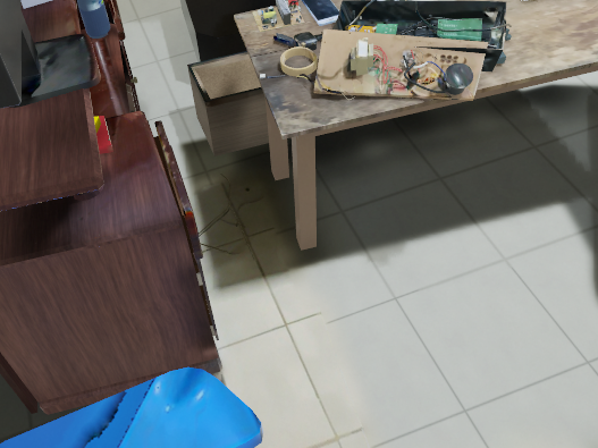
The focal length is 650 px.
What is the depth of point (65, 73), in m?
1.212
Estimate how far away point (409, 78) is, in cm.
142.8
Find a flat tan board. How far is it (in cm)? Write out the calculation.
Position in the image: (358, 76)
Endpoints: (317, 62), (479, 75)
Apparent span = sqrt((479 - 317)^2 + (75 - 62)^2) = 163 px
Real span: about 35.2 cm
Depth = focal length * real span / apparent span = 650 * 35.2 / 163 = 140.4 cm
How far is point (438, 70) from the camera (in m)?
1.443
